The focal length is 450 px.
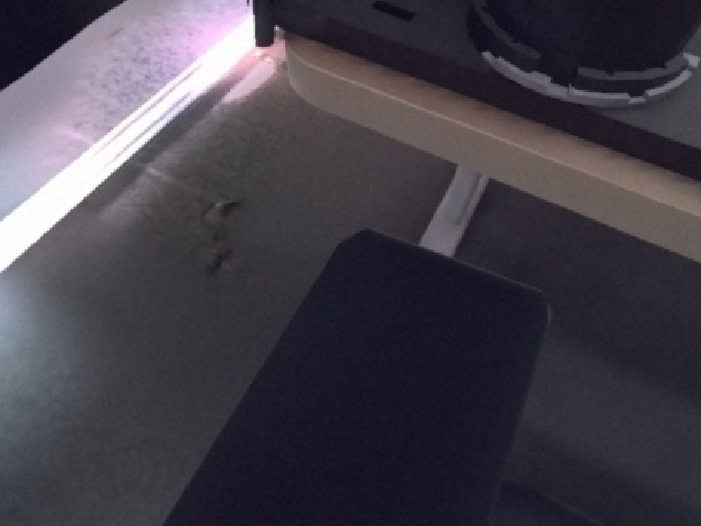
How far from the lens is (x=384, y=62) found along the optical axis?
0.14 meters

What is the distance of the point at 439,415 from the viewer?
0.364 ft

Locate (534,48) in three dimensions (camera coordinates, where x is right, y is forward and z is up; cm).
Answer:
(5.3, 12.2, 6.1)

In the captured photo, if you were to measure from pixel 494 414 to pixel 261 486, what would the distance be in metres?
0.06

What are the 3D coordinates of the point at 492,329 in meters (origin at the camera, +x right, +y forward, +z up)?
(0.039, 0.121, -0.017)

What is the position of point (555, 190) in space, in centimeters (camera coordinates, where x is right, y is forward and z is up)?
(6.6, 13.9, 2.4)

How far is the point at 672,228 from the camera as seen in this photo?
129 millimetres

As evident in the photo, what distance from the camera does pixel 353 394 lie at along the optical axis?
0.374 feet

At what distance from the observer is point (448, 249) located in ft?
2.46

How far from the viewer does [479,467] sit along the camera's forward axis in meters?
0.11

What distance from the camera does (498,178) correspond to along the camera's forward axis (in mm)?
147

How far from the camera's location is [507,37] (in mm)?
125

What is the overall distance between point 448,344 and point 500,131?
6.7cm

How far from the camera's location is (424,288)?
12.7 centimetres

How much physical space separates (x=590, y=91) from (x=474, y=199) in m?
0.71

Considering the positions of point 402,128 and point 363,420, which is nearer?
point 363,420

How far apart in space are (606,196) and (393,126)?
2.76 inches

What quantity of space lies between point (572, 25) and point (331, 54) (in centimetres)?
7.6

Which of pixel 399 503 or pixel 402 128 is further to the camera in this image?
pixel 402 128
